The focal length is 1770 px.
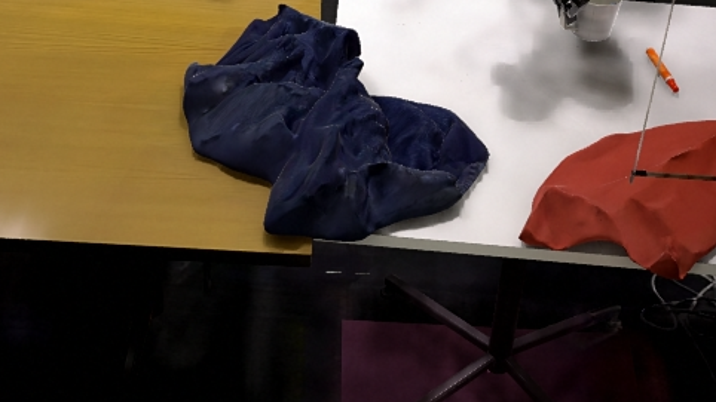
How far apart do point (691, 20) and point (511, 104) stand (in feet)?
1.56

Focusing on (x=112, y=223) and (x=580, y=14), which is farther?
(x=580, y=14)

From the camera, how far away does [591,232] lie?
9.381 feet

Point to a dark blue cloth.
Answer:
(337, 157)

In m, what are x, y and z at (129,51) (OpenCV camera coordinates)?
(-0.415, -0.273, 3.202)

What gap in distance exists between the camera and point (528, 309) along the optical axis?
3.81 meters

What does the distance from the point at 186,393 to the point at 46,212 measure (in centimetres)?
81.5

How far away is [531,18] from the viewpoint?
3.38 m

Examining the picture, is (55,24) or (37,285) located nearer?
(55,24)

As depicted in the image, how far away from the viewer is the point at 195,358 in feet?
11.91

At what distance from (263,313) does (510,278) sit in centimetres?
61.3

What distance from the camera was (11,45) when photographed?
3.19 metres

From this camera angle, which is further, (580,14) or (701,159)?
(580,14)

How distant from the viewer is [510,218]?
292.0 cm

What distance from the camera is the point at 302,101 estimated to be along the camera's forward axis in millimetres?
2988

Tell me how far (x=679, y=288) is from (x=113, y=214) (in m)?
1.53

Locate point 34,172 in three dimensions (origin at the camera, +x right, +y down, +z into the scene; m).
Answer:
(-0.536, -0.047, 2.918)

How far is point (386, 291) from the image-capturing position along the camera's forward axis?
380.0cm
